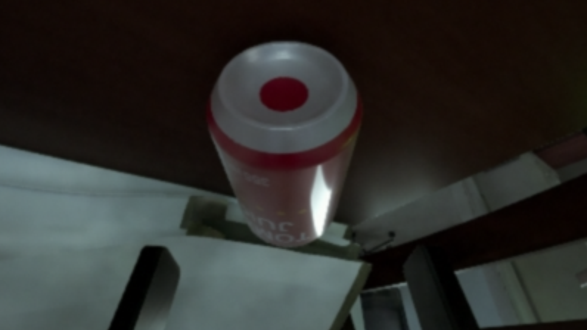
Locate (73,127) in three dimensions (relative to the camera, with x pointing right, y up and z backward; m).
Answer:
(-0.139, 0.025, -0.176)

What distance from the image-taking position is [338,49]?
13.3 cm

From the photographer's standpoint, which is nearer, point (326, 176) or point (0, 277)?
point (326, 176)

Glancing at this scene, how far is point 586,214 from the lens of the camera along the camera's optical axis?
0.222 metres

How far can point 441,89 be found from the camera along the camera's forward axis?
0.513 feet

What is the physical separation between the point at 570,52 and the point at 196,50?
183 millimetres

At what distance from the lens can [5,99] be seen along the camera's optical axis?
15.5 cm

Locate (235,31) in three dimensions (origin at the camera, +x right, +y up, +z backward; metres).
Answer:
(-0.026, 0.061, -0.124)

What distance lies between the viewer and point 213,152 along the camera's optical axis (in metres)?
0.203

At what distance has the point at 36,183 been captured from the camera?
0.204m

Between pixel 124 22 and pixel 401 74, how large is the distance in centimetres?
13.4

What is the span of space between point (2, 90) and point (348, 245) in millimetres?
270

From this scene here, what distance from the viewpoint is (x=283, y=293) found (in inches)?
10.80

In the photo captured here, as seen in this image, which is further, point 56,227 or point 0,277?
point 56,227

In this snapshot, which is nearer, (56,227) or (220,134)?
(220,134)

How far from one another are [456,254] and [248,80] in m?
0.301

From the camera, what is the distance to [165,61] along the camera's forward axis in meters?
0.136
